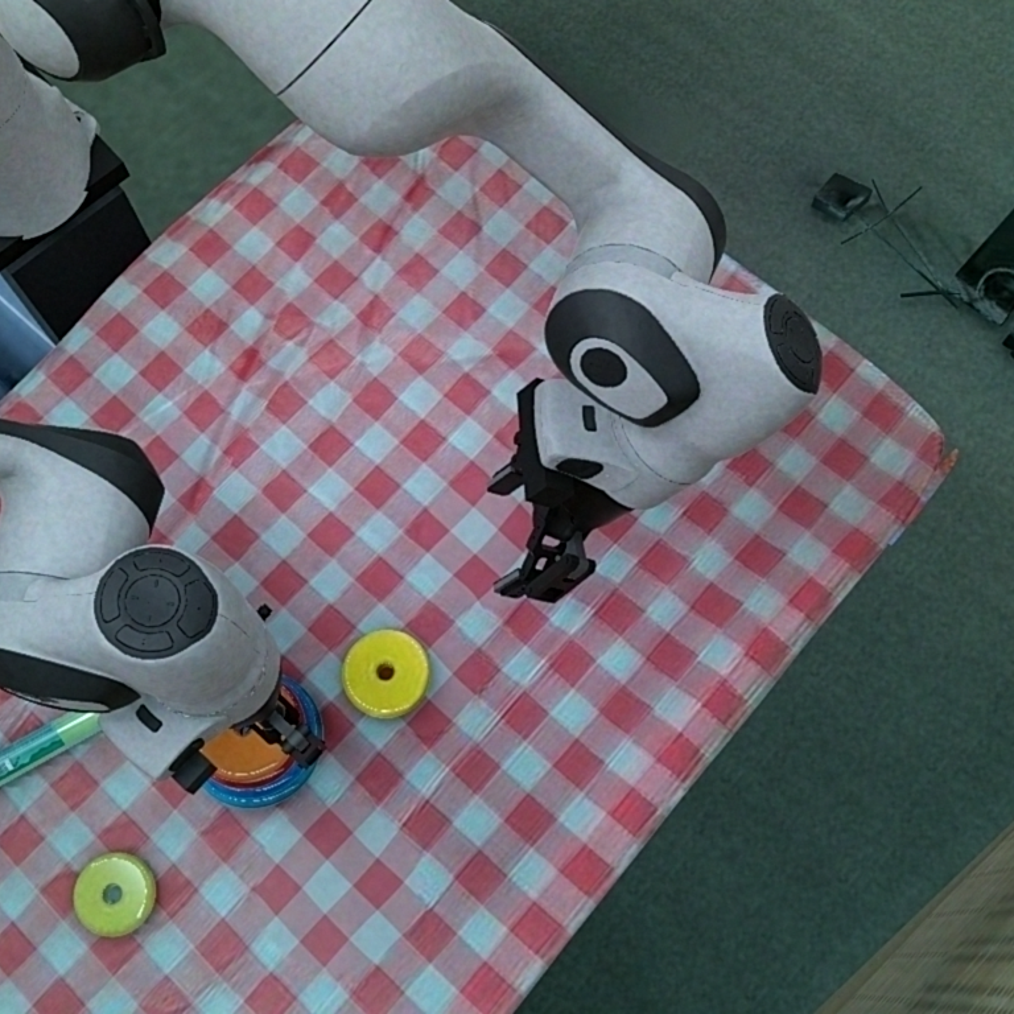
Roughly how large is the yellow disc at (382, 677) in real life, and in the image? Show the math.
True span ~ 7.5 cm
Edge pixels: (355, 705), (417, 643)
Apparent span = sqrt((417 - 355)**2 + (705 - 643)**2) = 88 px
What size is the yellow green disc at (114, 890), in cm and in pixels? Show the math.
True span ~ 6.6 cm
Edge pixels: (114, 852), (114, 936)
Apparent span = 936 - 852 = 84 px
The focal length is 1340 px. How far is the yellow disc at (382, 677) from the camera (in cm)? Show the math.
Distance from the camera = focal length * true span / apparent span = 1340 * 7.5 / 88 = 114.2 cm
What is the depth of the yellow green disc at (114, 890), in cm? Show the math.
Distance from the camera = focal length * true span / apparent span = 1340 * 6.6 / 84 = 105.3 cm
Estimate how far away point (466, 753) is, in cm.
113.9
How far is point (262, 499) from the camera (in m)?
1.227
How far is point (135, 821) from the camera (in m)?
1.135
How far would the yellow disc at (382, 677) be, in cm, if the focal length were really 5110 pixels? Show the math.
Distance from the camera = focal length * true span / apparent span = 5110 * 7.5 / 88 = 435.5 cm
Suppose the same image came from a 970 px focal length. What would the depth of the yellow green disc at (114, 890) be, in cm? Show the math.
Distance from the camera = focal length * true span / apparent span = 970 * 6.6 / 84 = 76.2 cm
